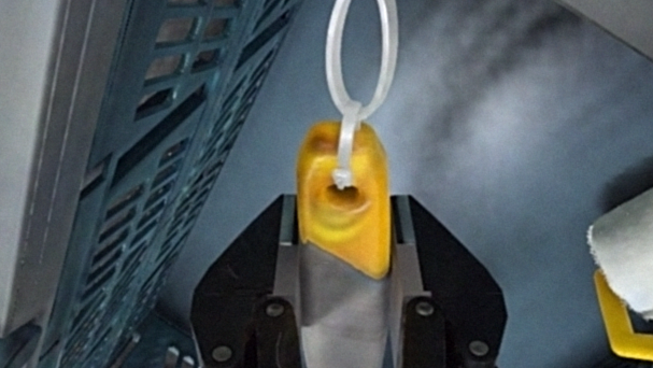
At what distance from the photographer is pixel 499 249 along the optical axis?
0.791 feet

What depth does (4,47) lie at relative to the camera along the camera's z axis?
0.076 meters

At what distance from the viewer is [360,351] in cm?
15.9

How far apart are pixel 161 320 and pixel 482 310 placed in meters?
0.251

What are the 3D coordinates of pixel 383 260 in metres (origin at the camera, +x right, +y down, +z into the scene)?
(0.013, 0.018, 0.136)

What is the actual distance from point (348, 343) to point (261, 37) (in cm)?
10.2

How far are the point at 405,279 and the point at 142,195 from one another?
0.070 metres

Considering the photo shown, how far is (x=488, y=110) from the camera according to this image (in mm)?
212

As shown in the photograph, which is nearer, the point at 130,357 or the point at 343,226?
the point at 343,226

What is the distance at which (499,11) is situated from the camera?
19.4 cm

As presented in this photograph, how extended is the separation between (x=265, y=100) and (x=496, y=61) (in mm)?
91

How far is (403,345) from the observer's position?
11.6cm

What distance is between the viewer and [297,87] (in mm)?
233

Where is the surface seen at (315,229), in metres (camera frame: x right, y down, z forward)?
(-0.002, 0.010, 0.128)

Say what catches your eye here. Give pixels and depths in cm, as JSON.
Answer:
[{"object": "scraper", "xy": [353, 166], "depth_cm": 11.7}, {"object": "paint roller", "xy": [633, 248], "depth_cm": 18.6}]

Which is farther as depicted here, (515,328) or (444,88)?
(515,328)

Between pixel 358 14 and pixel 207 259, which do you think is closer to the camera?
pixel 358 14

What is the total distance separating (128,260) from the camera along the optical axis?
0.187 meters
